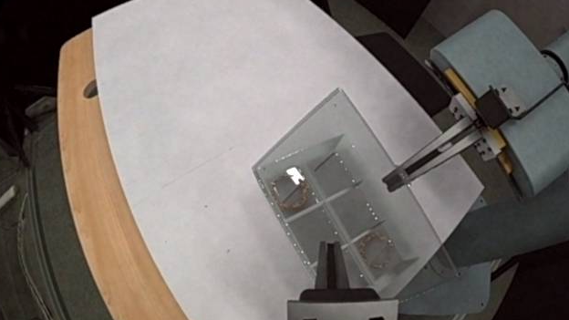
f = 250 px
How much farther forward along the gripper's pointing direction is the translucent divided box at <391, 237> than the fingertips, in millimeters?

Still 22 millimeters.

how far ahead along the gripper direction is the surface at <501, 93>
I need it in millimeters.

Estimated 20 millimeters.

Is the surface at <501, 93> positioned to the left or right of the gripper in this frame?

Going by the photo, right.

Depth reading at the surface at <235, 117>, in millimeters?

Maybe 329 millimeters.

The gripper tips — how far from the surface at <517, 100>, in millimeters?

Close to 190 millimeters.

